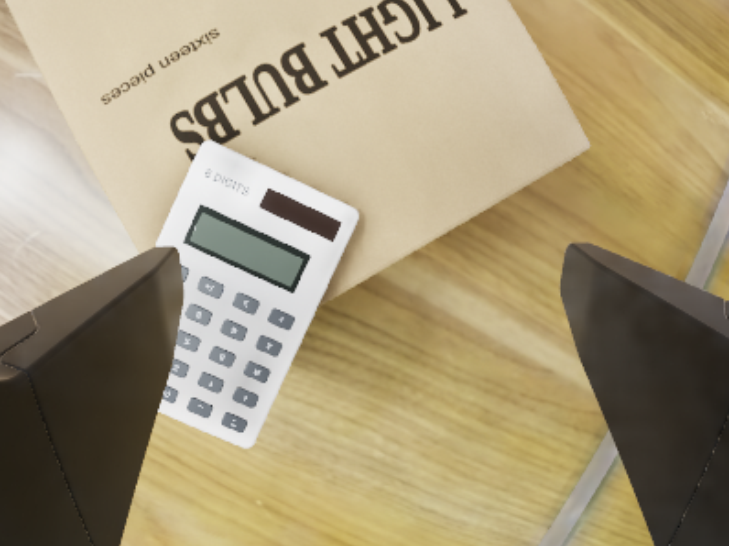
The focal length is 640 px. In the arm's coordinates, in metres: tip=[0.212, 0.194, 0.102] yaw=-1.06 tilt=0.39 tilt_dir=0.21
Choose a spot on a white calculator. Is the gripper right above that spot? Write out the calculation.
White calculator: at (261, 290)
Where the gripper would land: (323, 240)
Error right in the image ≈ -0.020 m
Error up in the image ≈ -0.015 m
Image right, in the arm's axes = (cos(yaw), sin(yaw)) = (cos(-1.06), sin(-1.06)) = (0.489, -0.872)
Image up, in the arm's axes = (-sin(yaw), cos(yaw)) = (0.872, 0.489)
Move = error right × image right + error up × image up = -0.020 × (0.489, -0.872) + (-0.015) × (0.872, 0.489) = (-0.023, 0.010) m
New position = tip + move = (0.212, 0.194) + (-0.023, 0.010) = (0.189, 0.204) m
Distance to move = √((-0.023)² + 0.010²) = 0.025 m
Lined up (within 0.02 m)? 0.025 ≥ 0.02, so no
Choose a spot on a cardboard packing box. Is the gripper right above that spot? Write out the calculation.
Cardboard packing box: at (413, 77)
Where the gripper would land: (323, 240)
Error right in the image ≈ 0.030 m
Error up in the image ≈ 0.053 m
Image right, in the arm's axes = (cos(yaw), sin(yaw)) = (cos(-1.06), sin(-1.06)) = (0.489, -0.872)
Image up, in the arm's axes = (-sin(yaw), cos(yaw)) = (0.872, 0.489)
Move = error right × image right + error up × image up = 0.030 × (0.489, -0.872) + 0.053 × (0.872, 0.489) = (0.061, 0.000) m
New position = tip + move = (0.212, 0.194) + (0.061, 0.000) = (0.273, 0.194) m
Distance to move = √(0.061² + 0.000²) = 0.061 m
Lined up (within 0.02 m)? 0.061 ≥ 0.02, so no
